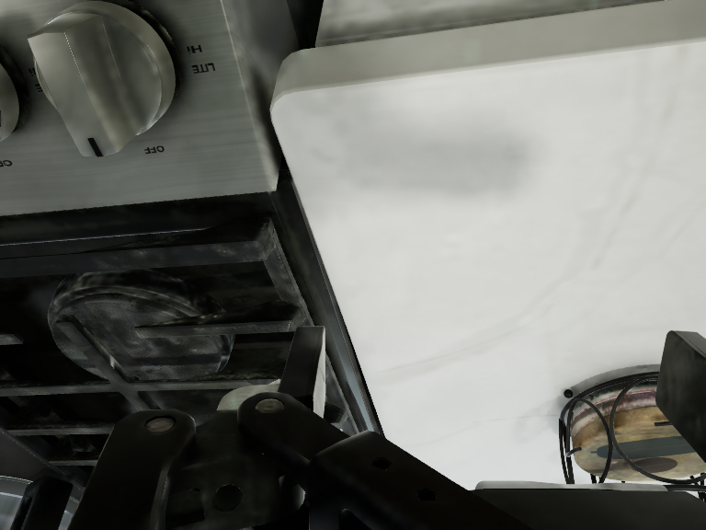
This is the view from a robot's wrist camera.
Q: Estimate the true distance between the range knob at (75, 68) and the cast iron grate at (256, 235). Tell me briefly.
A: Roughly 4.1 inches in a straight line.
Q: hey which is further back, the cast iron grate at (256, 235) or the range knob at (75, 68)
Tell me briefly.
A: The cast iron grate lies farther out.
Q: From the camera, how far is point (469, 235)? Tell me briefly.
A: 12.3 inches or so.
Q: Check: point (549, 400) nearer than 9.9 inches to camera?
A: No.
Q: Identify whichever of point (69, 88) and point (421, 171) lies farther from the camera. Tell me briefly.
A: Probably point (421, 171).
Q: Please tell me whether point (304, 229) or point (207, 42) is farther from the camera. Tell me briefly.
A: Point (304, 229) lies farther out.
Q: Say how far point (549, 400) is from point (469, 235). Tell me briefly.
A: It's about 7.3 inches.
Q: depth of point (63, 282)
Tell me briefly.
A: Maybe 15.7 inches.
